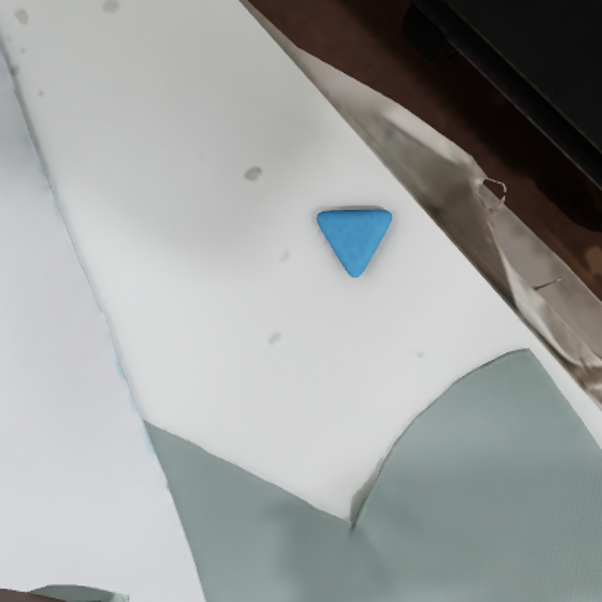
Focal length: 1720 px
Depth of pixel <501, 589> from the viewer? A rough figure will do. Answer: 75 centimetres
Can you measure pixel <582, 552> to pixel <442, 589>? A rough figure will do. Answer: 6 centimetres
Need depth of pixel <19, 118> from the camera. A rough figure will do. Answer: 78 centimetres
